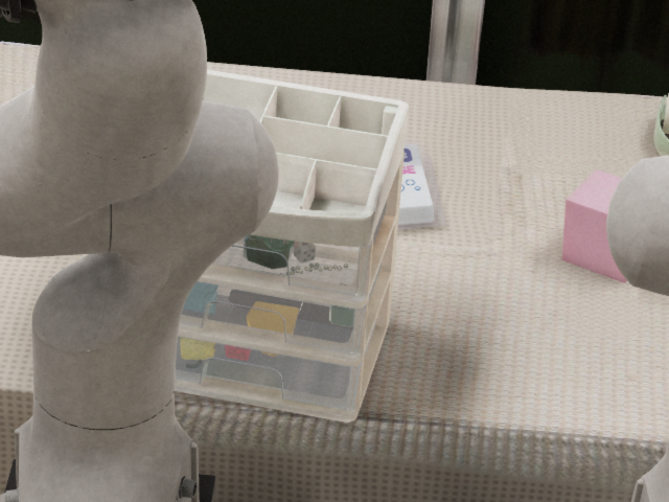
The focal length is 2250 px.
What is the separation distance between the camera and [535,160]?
2.353 metres

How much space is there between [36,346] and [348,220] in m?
0.299

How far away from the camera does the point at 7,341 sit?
2.047 m

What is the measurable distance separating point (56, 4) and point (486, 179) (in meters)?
1.011

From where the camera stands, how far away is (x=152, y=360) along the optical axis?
1.697 m

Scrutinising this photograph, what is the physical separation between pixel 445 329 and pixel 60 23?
2.637ft

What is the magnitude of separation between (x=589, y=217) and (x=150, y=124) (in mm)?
837

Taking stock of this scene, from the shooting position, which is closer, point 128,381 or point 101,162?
point 101,162

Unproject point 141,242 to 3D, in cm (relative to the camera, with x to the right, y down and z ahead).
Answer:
(-13.9, -0.6, 162.6)

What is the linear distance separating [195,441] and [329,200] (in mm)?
260

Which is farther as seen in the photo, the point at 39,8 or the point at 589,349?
the point at 589,349

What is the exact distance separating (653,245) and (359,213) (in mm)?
339

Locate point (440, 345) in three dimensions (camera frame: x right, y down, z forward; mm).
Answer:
(98, 87, 2078)

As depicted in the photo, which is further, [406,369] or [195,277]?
[406,369]

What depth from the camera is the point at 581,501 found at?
79.60 inches

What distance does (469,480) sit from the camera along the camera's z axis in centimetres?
201.7

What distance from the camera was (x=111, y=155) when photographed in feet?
4.738

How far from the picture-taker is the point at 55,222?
61.69 inches

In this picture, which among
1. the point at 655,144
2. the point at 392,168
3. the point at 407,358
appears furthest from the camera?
the point at 655,144

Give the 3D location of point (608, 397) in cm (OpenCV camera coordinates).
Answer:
(24.7, 13.2, 202.8)

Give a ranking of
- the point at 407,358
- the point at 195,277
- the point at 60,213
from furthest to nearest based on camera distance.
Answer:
1. the point at 407,358
2. the point at 195,277
3. the point at 60,213

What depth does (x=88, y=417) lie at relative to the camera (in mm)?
1709

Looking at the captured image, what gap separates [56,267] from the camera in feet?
7.041
